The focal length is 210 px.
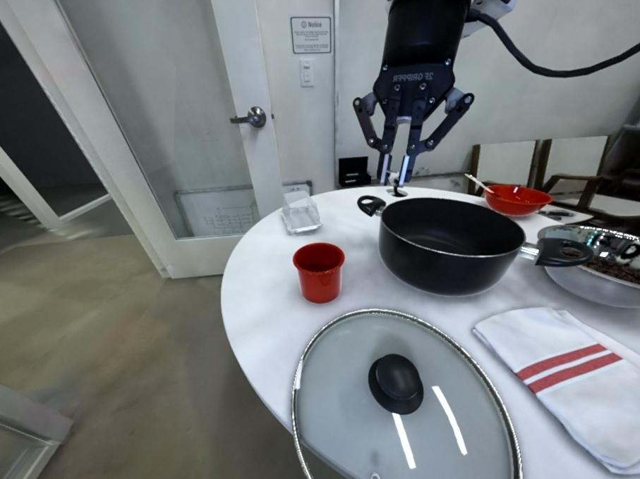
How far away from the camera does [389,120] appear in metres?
0.25

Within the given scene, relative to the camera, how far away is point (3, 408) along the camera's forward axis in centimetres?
63.2

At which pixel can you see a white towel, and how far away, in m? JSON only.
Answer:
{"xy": [619, 429], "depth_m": 0.203}

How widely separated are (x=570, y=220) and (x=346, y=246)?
153.1 centimetres

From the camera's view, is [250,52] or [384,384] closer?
[384,384]

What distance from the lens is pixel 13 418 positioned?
25.47 inches

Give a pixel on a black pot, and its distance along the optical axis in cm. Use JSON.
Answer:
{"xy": [436, 239], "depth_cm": 53.4}

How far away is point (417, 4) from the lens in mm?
202

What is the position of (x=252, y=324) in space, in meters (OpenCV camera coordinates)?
(-0.116, 0.148, 0.346)

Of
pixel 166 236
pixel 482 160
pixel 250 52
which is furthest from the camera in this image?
pixel 482 160

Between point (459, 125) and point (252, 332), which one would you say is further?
point (459, 125)

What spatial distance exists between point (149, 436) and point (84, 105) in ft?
4.85

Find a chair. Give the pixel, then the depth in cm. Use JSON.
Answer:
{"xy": [599, 210], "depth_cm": 131.3}

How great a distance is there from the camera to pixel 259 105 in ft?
3.54

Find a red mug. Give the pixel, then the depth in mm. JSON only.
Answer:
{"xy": [315, 265], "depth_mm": 424}

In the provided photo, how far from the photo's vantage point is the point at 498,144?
1492 millimetres

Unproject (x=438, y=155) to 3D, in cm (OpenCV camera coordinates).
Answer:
(85.1, -59.1, 154.3)

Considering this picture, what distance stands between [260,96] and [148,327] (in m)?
1.42

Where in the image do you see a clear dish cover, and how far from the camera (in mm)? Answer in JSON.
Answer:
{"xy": [302, 211], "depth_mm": 573}

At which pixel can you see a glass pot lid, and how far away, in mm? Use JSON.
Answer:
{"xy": [434, 415], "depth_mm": 206}

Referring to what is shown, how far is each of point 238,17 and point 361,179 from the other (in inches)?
39.92

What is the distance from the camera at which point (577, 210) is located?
1345 millimetres

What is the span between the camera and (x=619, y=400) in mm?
223
